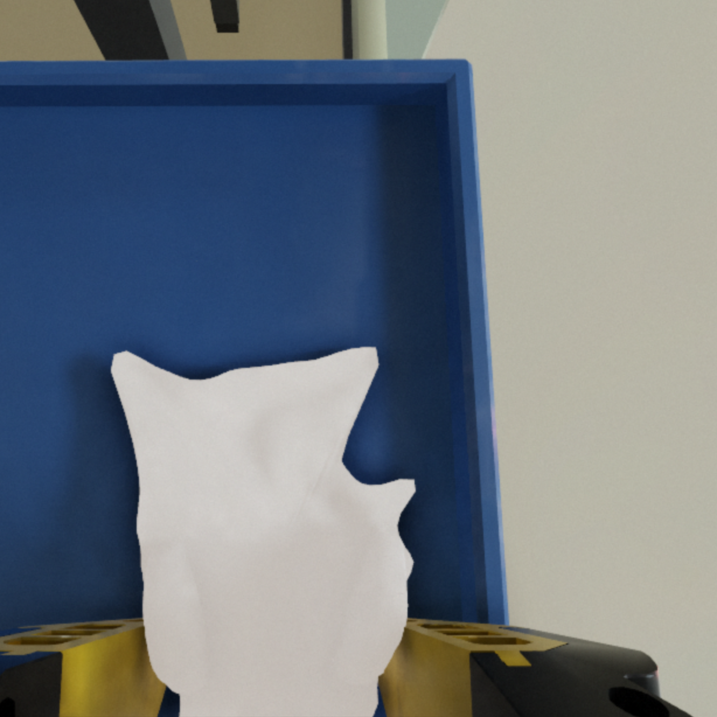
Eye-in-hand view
The spot at column 175, row 613 lies at roughly 9.5 cm from the camera.
The camera is separated from the white cloth located at column 241, row 482 by 11.4 cm.
In camera coordinates, the spot at column 131, row 106 has a depth of 12.5 cm.
The estimated depth of the spot at column 131, row 384 from the camera is 11.2 cm.
